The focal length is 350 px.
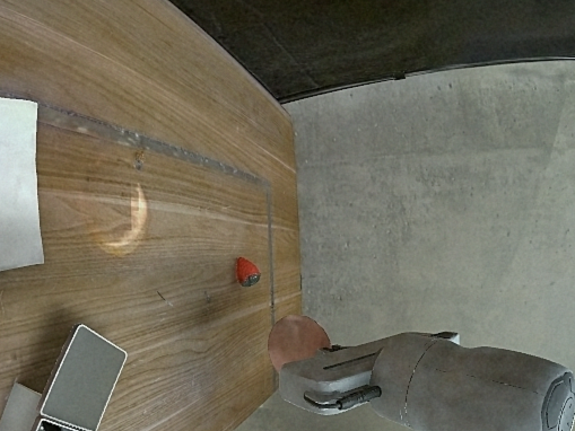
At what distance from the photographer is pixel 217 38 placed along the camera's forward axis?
24.86 inches

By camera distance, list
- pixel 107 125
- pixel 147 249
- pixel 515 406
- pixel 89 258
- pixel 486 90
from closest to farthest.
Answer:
pixel 515 406, pixel 89 258, pixel 107 125, pixel 147 249, pixel 486 90

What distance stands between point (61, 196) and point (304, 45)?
1.988 feet

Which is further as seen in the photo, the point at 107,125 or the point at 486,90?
the point at 486,90

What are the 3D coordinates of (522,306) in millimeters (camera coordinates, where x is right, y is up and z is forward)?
(645, -222, 773)

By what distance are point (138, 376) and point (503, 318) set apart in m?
0.884

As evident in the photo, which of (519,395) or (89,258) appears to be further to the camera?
(89,258)

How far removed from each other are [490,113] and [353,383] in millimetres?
887

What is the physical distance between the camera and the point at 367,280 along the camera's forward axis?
91.7 centimetres

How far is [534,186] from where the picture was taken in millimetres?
792

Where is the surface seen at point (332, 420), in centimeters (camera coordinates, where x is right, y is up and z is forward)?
(15.0, -59.9, 89.8)

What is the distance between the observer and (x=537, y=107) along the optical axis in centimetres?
80.1

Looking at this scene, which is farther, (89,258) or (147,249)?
(147,249)

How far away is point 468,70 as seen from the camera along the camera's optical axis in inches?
34.39

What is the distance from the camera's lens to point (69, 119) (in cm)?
29.2

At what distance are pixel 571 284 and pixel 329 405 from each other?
89.7cm

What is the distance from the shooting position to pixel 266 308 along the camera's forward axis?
0.723m

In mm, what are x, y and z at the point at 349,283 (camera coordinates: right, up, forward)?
(173, -184, 932)

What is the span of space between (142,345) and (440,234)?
0.775 meters

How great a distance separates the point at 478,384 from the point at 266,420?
94.2cm

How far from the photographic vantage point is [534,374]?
182 millimetres

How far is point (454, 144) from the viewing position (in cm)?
87.5

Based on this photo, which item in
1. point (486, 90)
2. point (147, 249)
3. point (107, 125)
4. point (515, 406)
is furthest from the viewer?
point (486, 90)
